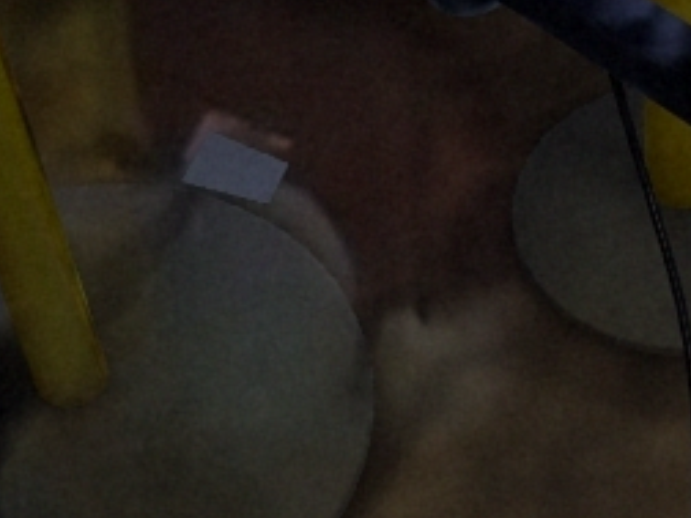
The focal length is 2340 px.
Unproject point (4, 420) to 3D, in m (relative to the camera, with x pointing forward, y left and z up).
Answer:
(2.224, 0.321, -0.153)

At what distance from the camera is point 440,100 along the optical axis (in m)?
2.507

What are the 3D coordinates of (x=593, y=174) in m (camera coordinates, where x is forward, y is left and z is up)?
(2.356, -0.251, 0.086)

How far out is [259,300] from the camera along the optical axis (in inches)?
90.67

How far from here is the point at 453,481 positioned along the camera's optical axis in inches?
87.00

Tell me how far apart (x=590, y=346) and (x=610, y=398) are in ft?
0.213

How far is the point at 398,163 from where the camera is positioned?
8.065ft

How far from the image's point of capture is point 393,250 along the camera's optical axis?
93.98 inches

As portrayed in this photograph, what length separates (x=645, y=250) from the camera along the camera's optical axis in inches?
90.16

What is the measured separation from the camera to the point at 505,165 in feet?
8.013

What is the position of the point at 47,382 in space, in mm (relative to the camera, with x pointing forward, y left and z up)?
(2192, 276, -115)

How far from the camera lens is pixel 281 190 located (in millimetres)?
2450

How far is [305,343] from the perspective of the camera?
7.463 feet

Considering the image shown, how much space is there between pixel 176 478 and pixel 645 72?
1.430m
